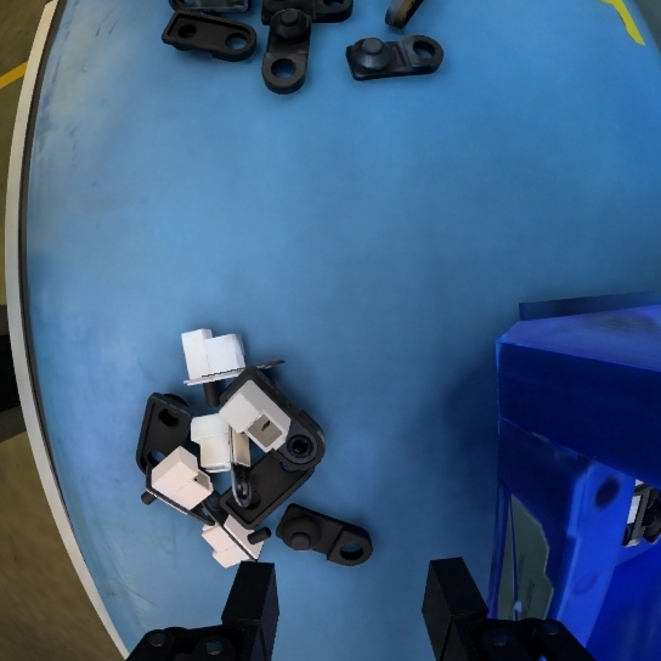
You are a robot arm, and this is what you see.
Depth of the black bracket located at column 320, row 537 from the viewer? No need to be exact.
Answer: Roughly 16 cm.
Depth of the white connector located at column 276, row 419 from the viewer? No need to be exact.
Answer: Roughly 13 cm.
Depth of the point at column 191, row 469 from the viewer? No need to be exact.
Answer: Roughly 14 cm.
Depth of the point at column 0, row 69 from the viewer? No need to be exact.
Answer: Roughly 89 cm.
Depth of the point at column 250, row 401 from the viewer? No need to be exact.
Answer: Roughly 12 cm.
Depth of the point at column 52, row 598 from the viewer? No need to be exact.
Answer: Roughly 106 cm.
